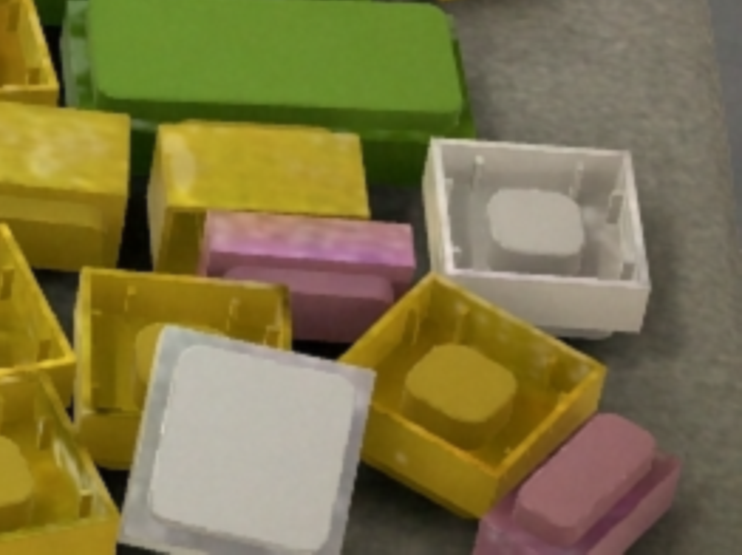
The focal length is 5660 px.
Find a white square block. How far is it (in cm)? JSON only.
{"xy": [581, 276], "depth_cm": 88.5}
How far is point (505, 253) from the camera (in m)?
0.88
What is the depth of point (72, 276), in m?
0.88
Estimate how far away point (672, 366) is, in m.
0.88
